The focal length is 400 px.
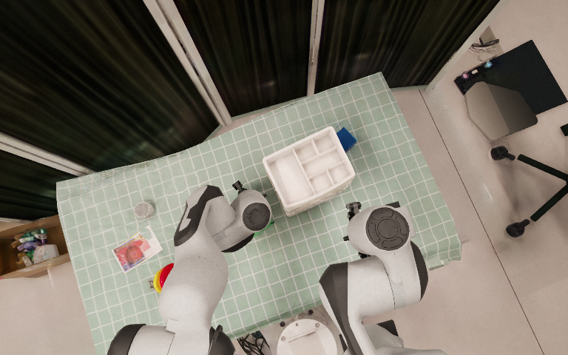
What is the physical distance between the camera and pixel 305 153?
3.736ft

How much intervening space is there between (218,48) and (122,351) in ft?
3.46

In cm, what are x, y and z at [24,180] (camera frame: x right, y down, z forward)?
(-86.4, 1.1, 133.0)

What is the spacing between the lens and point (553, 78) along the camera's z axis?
6.874 feet

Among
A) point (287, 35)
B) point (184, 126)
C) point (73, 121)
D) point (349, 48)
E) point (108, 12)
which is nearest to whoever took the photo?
point (108, 12)

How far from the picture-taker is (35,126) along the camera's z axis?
42.13 inches

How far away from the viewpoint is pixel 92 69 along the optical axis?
1086 mm

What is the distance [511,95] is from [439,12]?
0.93 m

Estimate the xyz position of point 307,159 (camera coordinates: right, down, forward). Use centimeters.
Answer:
(6.6, -5.1, 113.5)

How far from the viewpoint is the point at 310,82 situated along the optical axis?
191.0cm

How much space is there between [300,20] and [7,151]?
98.0cm

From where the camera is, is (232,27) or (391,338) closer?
(391,338)

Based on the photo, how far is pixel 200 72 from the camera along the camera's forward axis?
1505 millimetres

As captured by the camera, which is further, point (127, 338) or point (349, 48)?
point (349, 48)

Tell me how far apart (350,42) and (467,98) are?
868mm

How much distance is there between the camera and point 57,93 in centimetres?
104.7

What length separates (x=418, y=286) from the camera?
2.145 feet
